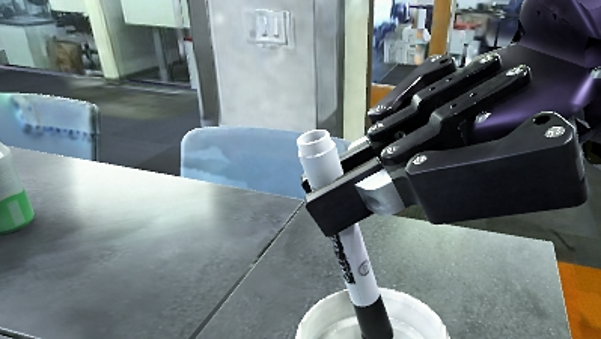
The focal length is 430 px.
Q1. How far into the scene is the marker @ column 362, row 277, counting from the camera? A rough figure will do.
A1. 21cm

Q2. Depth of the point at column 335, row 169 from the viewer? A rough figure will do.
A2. 19cm

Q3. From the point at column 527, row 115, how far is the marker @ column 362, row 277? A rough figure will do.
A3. 11cm

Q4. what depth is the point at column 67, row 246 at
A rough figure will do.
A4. 61cm

